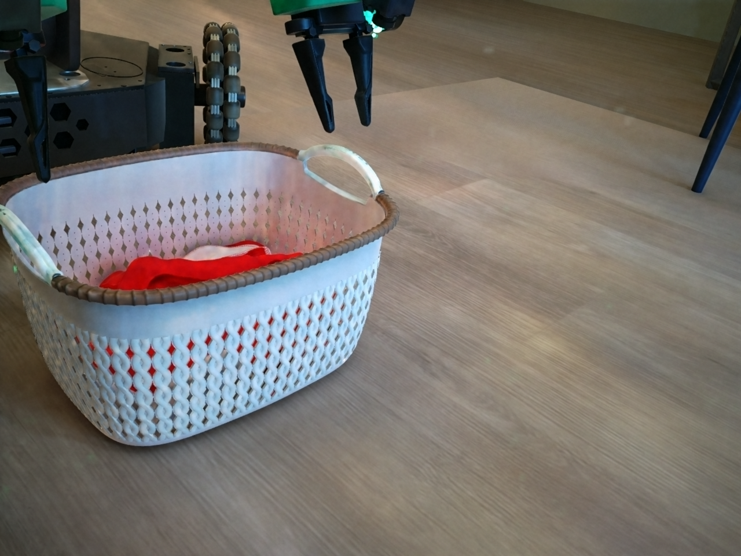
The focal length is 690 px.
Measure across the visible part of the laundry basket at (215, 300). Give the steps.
Real size: about 26.4 cm
Opposite edges: (30, 325), (381, 237)
Apparent size = sqrt((381 - 30)^2 + (325 - 237)^2) = 362 px
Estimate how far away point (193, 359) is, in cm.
47.1
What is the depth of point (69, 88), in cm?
80.1
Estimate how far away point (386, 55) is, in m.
1.873
